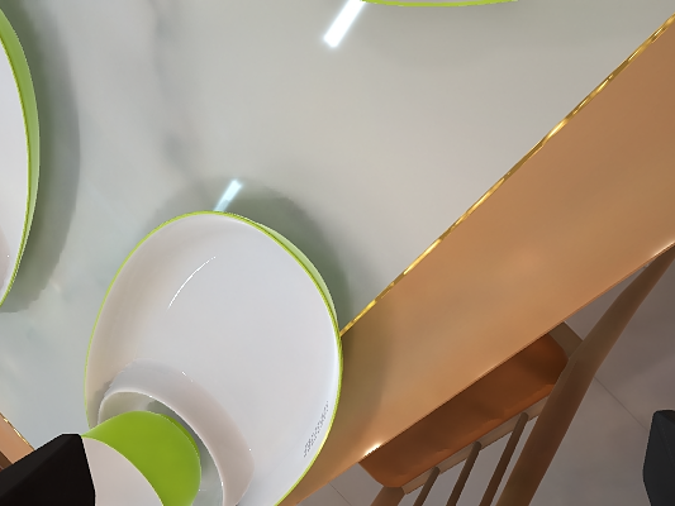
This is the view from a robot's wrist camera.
Input: How far does the point at x=289, y=395 lie from the point of view of this shot, in cm? Round it. Don't use digits.
Output: Fifty-two centimetres.
Input: Range to the point at x=145, y=457, in cm? Round it. Don't use digits.
Output: Fifty-six centimetres.
Input: What depth would a depth sensor at the camera report for the oval plate located at x=256, y=319, in cm? Round it. Don't use digits.
Output: Fifty centimetres.
Input: Determine whether the point at x=298, y=253 or the point at x=365, y=461 is closer to the camera.
Output: The point at x=298, y=253.
Input: For this image, determine the depth of the point at x=124, y=328. Use cm. Round it. Don't use digits.
Output: Fifty-eight centimetres.
